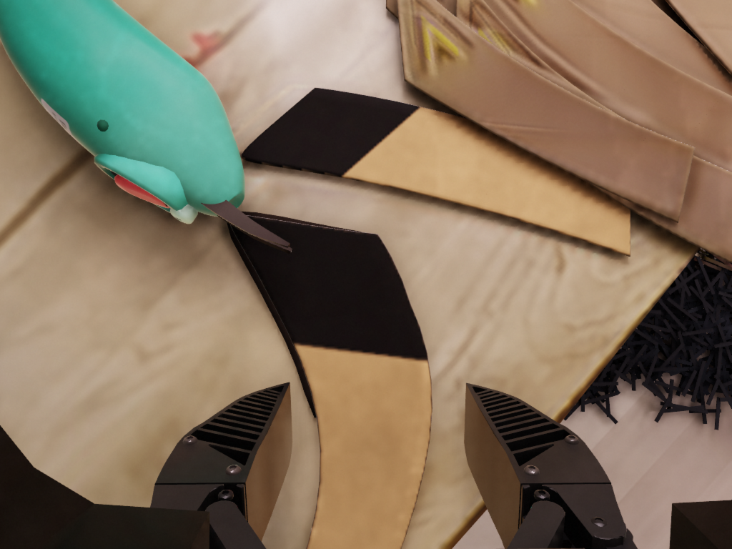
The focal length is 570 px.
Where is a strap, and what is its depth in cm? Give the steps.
Pixel: (634, 166)
Edges: (399, 30), (684, 192)
Size in pixels = sqrt((684 - 399)^2 + (192 - 30)^2) = 328 px
Real size: about 13.3 cm
Depth = focal length * real size / size in pixels = 570 * 13.3 / 328 = 23.1 cm
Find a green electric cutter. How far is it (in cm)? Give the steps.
Pixel: (125, 110)
Edges: (99, 168), (202, 74)
Size in pixels = sqrt((202 - 99)^2 + (168 - 74)^2) = 139 px
Real size: about 5.1 cm
Depth = focal length * real size / size in pixels = 570 * 5.1 / 139 = 20.9 cm
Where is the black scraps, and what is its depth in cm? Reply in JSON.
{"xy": [699, 329], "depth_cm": 74.0}
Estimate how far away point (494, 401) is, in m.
0.18
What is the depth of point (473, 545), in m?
0.71
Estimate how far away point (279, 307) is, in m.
0.23
